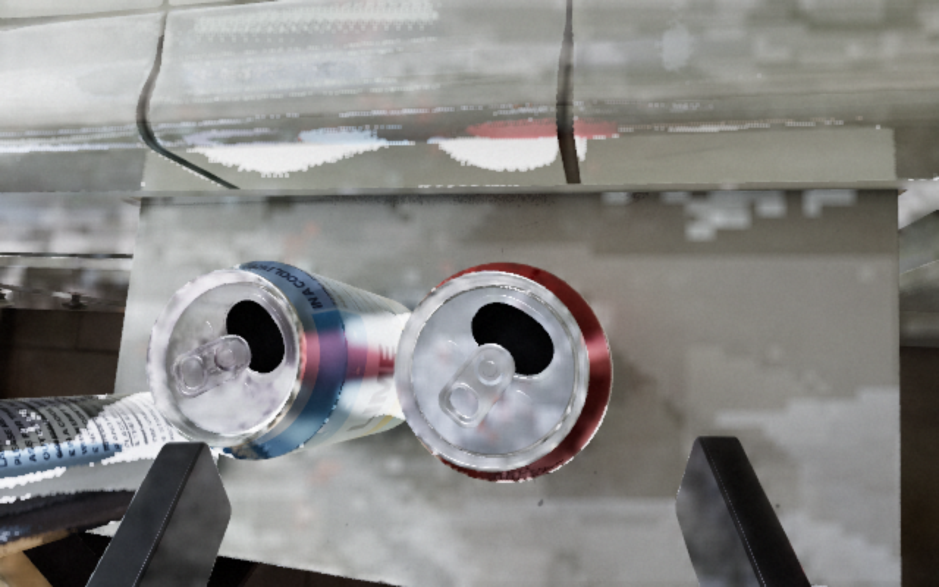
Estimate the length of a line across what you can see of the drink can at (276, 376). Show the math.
True size ≈ 6.2 cm
Edge pixels: (272, 457), (283, 262)
Size in the image = √((283 − 272)² + (457 − 262)²) = 195 px
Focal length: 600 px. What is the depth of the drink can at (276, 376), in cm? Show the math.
Depth = focal length × true size ÷ size in the image = 600 × 6.2 ÷ 195 = 19.1 cm
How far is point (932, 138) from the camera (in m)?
0.181
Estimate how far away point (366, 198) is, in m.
0.314
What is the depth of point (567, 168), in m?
0.225
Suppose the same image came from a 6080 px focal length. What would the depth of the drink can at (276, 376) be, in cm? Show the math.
Depth = focal length × true size ÷ size in the image = 6080 × 6.2 ÷ 195 = 193.3 cm
